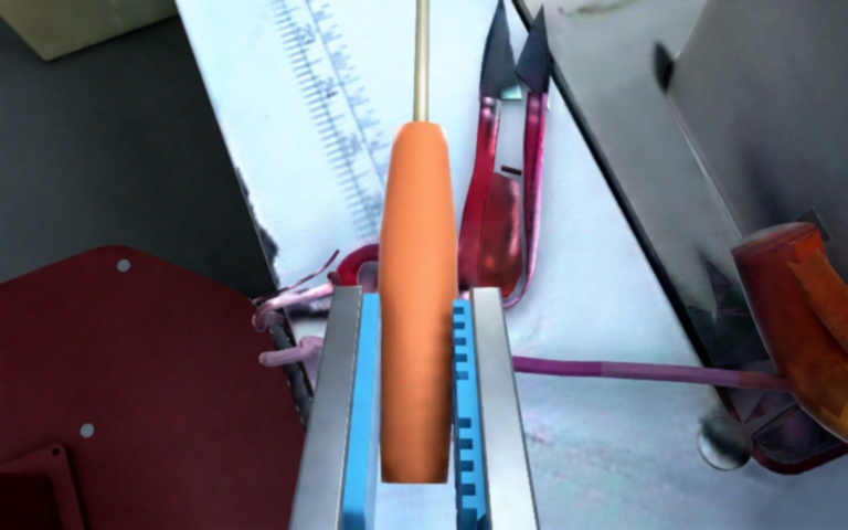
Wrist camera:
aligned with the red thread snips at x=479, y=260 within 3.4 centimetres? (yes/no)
no

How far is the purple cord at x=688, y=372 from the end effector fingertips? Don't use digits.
nine centimetres

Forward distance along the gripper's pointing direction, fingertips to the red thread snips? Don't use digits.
eight centimetres

